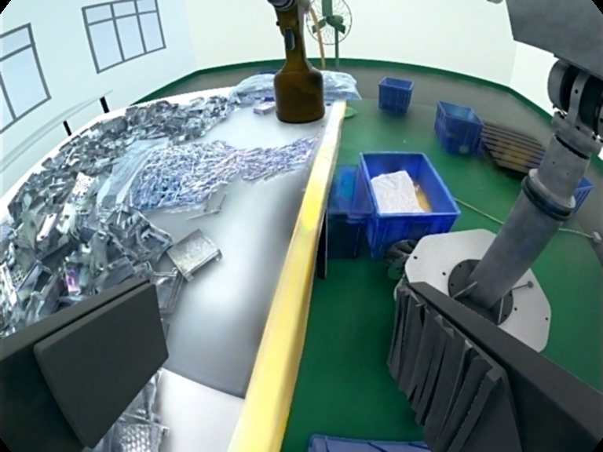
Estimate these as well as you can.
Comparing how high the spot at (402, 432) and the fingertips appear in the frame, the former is lower.
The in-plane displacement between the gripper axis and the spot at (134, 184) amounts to 9.2 inches left and 2.8 inches up.
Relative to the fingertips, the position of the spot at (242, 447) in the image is lower.
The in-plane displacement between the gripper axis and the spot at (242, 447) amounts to 1.2 inches left and 4.6 inches down.
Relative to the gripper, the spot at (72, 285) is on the left.
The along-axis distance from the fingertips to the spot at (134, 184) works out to 9.8 inches.
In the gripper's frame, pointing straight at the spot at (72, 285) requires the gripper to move down.
